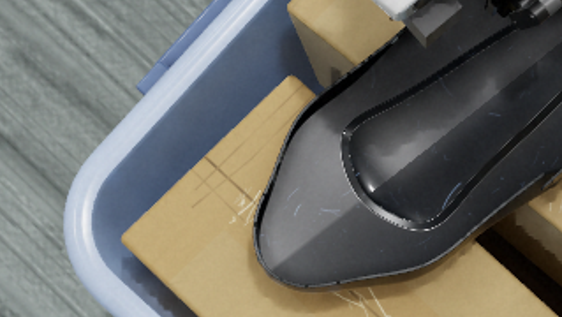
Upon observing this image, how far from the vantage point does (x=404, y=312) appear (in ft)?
3.439

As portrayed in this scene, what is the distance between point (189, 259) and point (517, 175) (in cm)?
21.1

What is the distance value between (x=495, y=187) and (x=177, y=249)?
203 millimetres

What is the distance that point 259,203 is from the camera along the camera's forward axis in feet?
3.359

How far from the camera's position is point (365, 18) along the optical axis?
110.0 centimetres

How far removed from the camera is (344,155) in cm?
106.0

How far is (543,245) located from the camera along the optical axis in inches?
44.91

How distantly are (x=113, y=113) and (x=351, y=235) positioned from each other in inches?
25.25

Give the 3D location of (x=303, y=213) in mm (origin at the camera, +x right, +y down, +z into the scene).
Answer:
(14, 34, 1048)

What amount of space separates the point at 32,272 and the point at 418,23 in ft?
2.671

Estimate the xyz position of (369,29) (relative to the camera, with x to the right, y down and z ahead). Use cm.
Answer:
(5.7, -8.3, 109.8)

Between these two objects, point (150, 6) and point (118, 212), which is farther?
point (150, 6)

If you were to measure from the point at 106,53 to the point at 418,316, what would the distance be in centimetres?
69.2

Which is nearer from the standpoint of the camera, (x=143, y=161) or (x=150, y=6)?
(x=143, y=161)

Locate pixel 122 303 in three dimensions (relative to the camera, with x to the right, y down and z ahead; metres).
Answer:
(-0.101, 0.092, 1.078)

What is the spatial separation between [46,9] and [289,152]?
675mm

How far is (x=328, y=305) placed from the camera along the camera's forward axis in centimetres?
105.4

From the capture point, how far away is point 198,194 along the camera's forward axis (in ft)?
3.520

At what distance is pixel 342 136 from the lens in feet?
3.488

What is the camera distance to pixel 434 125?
1069 mm
